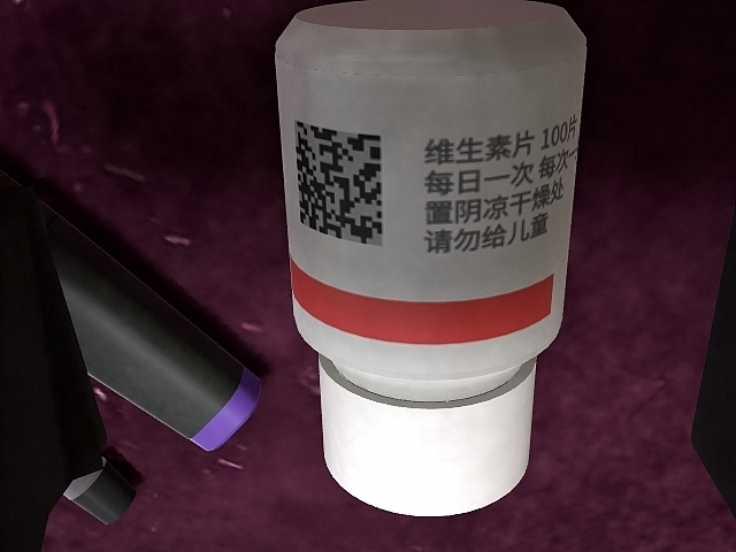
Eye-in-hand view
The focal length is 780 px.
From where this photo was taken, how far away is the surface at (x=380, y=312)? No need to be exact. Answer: about 0.09 m
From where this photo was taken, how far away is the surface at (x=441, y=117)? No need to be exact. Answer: about 0.08 m
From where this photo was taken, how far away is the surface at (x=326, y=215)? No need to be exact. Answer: about 0.09 m
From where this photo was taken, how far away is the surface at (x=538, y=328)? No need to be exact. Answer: about 0.09 m
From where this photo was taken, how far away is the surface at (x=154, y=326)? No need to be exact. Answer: about 0.12 m
